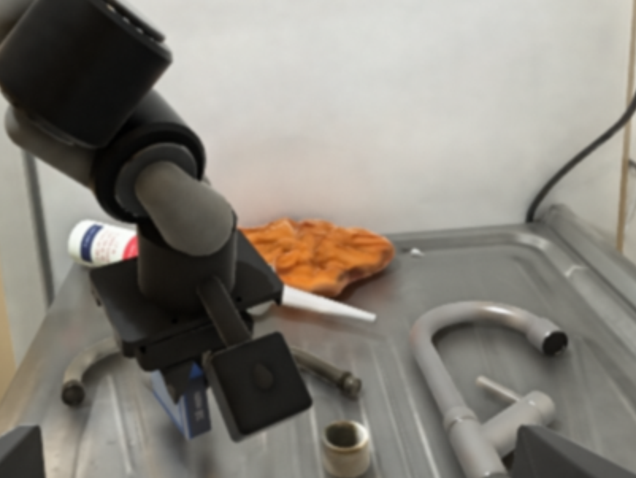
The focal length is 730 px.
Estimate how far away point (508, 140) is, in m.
0.762
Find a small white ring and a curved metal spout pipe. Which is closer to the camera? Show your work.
Small white ring: pixel (352, 454), depth ≈ 44.4 cm
Curved metal spout pipe: pixel (67, 394), depth ≈ 54.1 cm
Depths: 44.4 < 54.1
Closer: small white ring
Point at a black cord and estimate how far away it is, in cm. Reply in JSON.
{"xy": [617, 127], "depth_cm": 68.2}
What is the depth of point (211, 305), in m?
0.389
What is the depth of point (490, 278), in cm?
68.0
